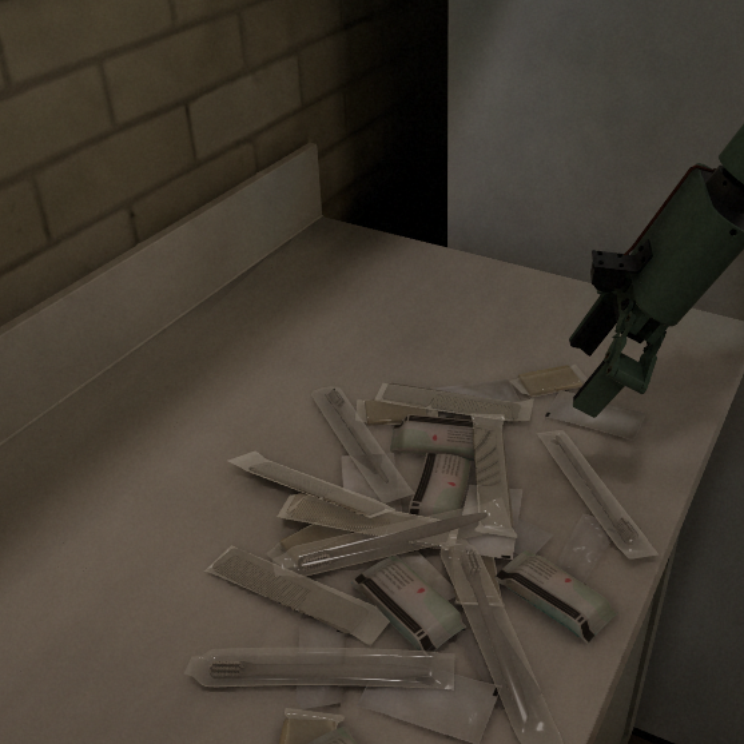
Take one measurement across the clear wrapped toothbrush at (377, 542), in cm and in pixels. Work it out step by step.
Actual size: about 19.6 cm
Endpoints: (273, 566), (507, 513)
Size in the image = sqrt((507 - 273)^2 + (566 - 513)^2) = 240 px
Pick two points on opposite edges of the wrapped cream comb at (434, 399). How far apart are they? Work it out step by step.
Actual size: about 15.5 cm
Endpoints: (378, 393), (531, 410)
Size in the image = sqrt((531 - 378)^2 + (410 - 393)^2) = 154 px
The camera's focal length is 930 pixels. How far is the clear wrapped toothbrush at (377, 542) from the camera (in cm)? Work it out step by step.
Depth = focal length * actual size / size in the image = 930 * 19.6 / 240 = 76.0 cm
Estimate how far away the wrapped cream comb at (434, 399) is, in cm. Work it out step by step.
Depth = focal length * actual size / size in the image = 930 * 15.5 / 154 = 93.6 cm
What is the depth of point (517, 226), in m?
1.207
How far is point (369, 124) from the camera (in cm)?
134.4
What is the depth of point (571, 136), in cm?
110.7
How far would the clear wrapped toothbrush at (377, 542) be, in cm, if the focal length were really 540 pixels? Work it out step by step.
Depth = focal length * actual size / size in the image = 540 * 19.6 / 240 = 44.1 cm
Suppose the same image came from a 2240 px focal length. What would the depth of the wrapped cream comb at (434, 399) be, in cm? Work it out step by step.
Depth = focal length * actual size / size in the image = 2240 * 15.5 / 154 = 225.5 cm
